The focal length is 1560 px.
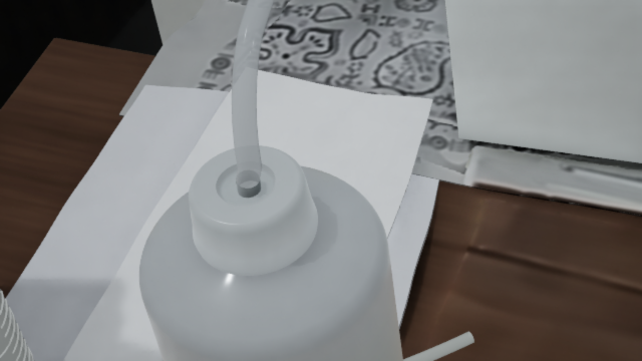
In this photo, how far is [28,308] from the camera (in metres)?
0.640

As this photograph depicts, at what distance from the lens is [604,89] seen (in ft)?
2.068

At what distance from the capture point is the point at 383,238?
0.459 m

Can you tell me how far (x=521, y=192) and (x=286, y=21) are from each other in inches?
6.36

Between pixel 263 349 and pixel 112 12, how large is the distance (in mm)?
623

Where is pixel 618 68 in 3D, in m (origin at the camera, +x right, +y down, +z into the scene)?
(0.118, -0.044, 0.621)

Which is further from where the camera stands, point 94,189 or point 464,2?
point 94,189

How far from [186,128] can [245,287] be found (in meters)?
0.272

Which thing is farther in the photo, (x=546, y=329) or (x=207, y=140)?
(x=207, y=140)

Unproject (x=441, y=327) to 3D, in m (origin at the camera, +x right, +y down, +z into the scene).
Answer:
(0.047, 0.057, 0.610)

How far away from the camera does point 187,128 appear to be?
704mm

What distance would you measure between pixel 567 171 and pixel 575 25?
72mm

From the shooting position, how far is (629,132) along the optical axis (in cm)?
64.0

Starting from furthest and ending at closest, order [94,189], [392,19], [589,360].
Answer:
[392,19], [94,189], [589,360]

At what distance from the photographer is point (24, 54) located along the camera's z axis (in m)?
1.007

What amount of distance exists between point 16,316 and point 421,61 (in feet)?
0.718

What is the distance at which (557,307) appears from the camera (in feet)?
2.002

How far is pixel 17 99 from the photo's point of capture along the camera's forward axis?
73.7 centimetres

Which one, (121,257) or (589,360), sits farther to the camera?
(121,257)

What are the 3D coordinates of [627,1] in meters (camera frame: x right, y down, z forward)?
(0.117, -0.069, 0.599)

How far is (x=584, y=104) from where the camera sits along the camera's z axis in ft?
2.097

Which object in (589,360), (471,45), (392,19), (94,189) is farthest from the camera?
(392,19)

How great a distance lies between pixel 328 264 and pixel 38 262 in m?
0.246
